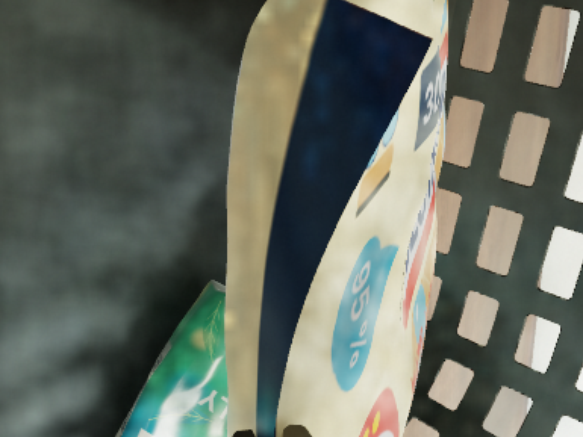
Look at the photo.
Hey, which is nearer the camera, point (179, 280) or point (503, 288)?
A) point (503, 288)
B) point (179, 280)
B

Point (427, 26) is how far from the camera?
A) 6.2 inches
B) 4.3 inches
B

Where along the depth axis is point (111, 366), counting from the camera?
A) 4.4 inches
B) 8.7 inches
C) 17.1 inches
B

Point (350, 227) is how far from the camera?
A) 2.6 inches
B) 3.8 inches
C) 1.8 inches
D) 1.3 inches
B

Judge whether point (533, 88) lies more than 20 inches away from the camera.
A) Yes
B) No
B

